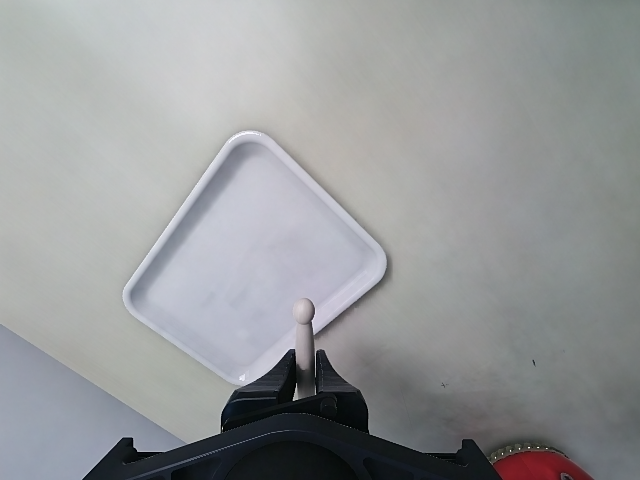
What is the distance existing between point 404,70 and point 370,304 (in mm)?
223

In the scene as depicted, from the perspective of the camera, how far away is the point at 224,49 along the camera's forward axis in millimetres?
164

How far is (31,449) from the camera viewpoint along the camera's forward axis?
0.757 ft

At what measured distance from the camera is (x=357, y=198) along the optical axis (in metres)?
0.194

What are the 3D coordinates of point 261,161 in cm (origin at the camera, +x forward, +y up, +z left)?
(18.6, 7.4, 5.5)

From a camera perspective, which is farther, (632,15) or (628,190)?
(628,190)

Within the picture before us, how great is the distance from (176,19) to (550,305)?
0.447m

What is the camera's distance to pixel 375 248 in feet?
0.634

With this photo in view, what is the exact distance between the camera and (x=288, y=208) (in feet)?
0.648

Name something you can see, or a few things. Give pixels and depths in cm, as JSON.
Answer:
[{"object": "white tray", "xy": [289, 240], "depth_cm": 20.8}, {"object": "wooden drumstick", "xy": [304, 316], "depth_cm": 13.0}]

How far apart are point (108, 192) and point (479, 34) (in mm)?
364

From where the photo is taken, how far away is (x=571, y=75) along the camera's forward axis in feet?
0.512

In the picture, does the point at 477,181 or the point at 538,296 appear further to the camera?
the point at 538,296

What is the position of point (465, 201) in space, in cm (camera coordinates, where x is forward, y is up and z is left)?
(18.9, 3.7, -13.9)

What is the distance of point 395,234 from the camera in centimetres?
20.2

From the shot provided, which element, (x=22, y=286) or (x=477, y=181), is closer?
(x=477, y=181)

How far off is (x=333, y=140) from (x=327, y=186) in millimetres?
41

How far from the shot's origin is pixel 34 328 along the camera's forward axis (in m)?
0.270
